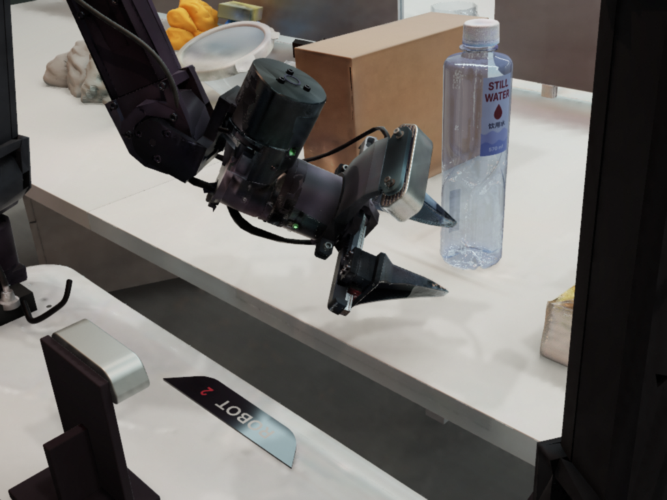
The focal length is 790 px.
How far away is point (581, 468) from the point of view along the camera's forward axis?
30.4 cm

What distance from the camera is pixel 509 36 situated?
1.237 meters

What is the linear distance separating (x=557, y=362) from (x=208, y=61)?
804 mm

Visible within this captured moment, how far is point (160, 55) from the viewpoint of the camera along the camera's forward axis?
0.592 metres

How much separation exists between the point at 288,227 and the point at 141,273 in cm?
161.6

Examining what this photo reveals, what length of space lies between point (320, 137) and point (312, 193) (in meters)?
0.302

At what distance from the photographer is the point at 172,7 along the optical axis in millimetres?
1832

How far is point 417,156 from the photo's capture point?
577 millimetres

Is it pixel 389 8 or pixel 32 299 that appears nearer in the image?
pixel 32 299

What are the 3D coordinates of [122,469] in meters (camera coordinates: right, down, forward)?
(-0.130, 0.135, 0.487)

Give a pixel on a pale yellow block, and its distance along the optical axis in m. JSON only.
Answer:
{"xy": [230, 8], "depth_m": 1.507}

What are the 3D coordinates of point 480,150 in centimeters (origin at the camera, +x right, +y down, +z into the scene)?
(13.0, -8.9, 70.4)

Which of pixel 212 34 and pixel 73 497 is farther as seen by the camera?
pixel 212 34

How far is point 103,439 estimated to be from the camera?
0.483 m

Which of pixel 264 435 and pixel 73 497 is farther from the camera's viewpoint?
pixel 264 435

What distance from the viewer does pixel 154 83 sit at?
615 mm

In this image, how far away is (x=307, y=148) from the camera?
92.7 cm

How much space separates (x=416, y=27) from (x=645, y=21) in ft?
2.436
